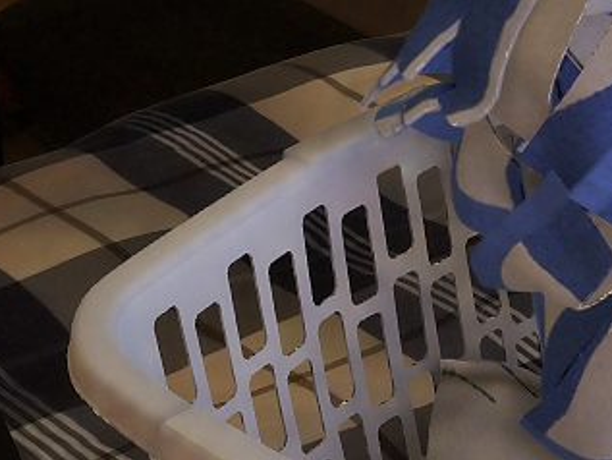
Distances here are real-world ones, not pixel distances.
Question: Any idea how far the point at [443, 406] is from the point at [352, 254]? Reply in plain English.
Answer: About 0.33 m apart.

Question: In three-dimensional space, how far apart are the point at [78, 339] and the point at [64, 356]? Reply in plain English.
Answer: Looks like 0.44 m.

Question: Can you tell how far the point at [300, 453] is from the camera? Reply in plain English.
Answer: Depth: 1.36 m.

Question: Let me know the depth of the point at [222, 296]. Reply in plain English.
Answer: Its depth is about 1.29 m.

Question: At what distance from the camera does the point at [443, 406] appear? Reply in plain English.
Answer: Its depth is about 1.42 m.

